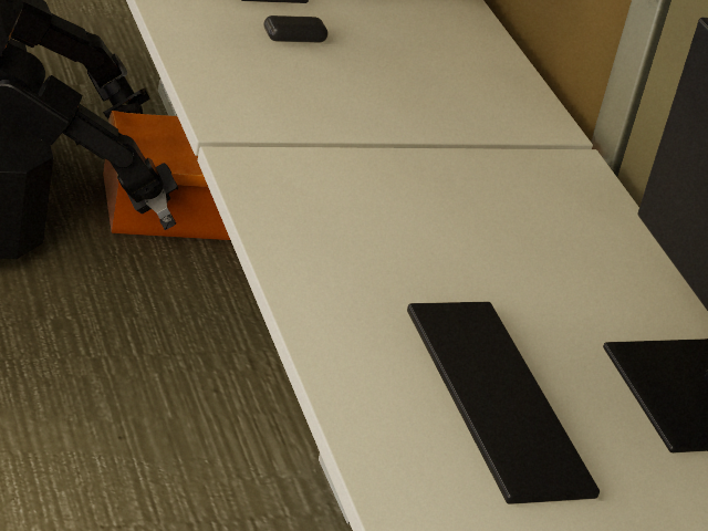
Input: In this image, is point column 551, row 168 over 6 meters away from the camera? True or false?
Output: False.
Input: How far back from the lens is point column 600, row 144, in meters? Round it. Digits only.
Output: 3.3
Input: Distance, point column 548, row 503 to point column 407, row 527, in meters? Round it. Digits only.
Output: 0.2
Input: How far back from the lens is point column 548, row 503, in meters? Round it. Digits only.
Output: 2.4
Input: Which object has the greater depth, point column 407, row 527 or point column 507, row 154?
Output: point column 507, row 154
Input: What depth would a depth sensor at the camera report for point column 18, row 417, in meters? Round it. Digits only.
Output: 3.6
